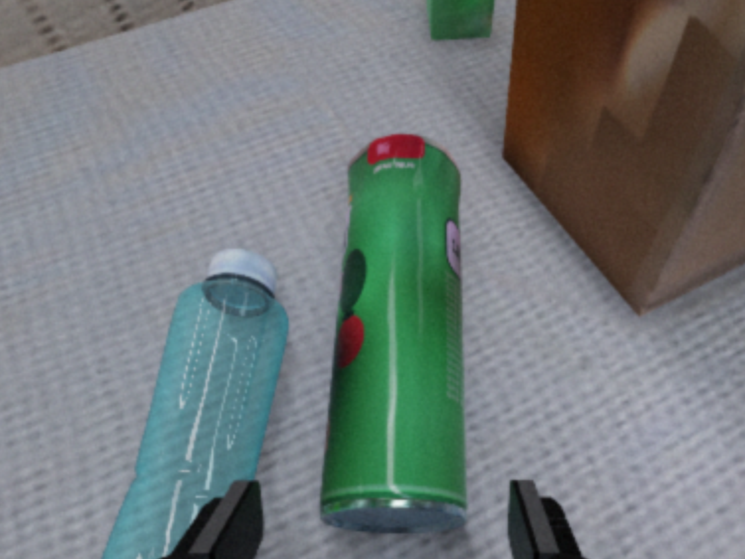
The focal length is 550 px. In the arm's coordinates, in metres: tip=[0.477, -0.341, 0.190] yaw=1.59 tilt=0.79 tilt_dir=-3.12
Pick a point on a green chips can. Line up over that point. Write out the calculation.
Green chips can: at (408, 188)
Spot straight below the gripper: (400, 546)
Error right in the picture ≈ 0.004 m
Error up in the picture ≈ 0.174 m
Picture right, in the arm's axes = (cos(yaw), sin(yaw)) = (cos(1.59), sin(1.59)) = (-0.019, 1.000)
Picture up, in the arm's axes = (-sin(yaw), cos(yaw)) = (-1.000, -0.019)
Move = error right × picture right + error up × picture up = 0.004 × (-0.019, 1.000) + 0.174 × (-1.000, -0.019) = (-0.174, 0.001) m
Goal = tip + move = (0.477, -0.341) + (-0.174, 0.001) = (0.303, -0.340) m
Distance to move = √((-0.174)² + 0.001²) = 0.174 m
Lined up to begin with (within 0.02 m)? 0.174 ≥ 0.02, so no
